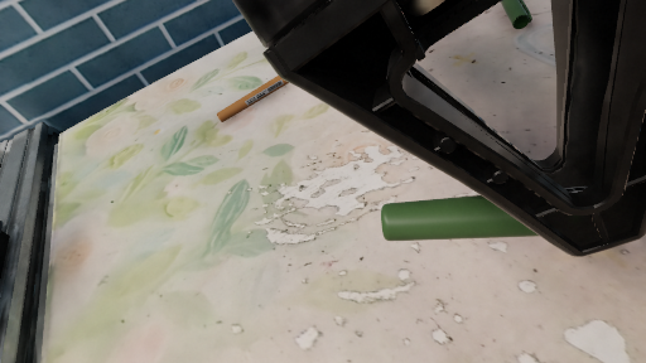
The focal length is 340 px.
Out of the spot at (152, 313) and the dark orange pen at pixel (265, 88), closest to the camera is the spot at (152, 313).
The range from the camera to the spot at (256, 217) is 24.0 cm.
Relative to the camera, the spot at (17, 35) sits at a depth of 40.3 cm.
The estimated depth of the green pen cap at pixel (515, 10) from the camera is 30.1 cm.
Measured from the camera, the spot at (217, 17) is 50.0 cm away.
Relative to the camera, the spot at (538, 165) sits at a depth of 8.5 cm.
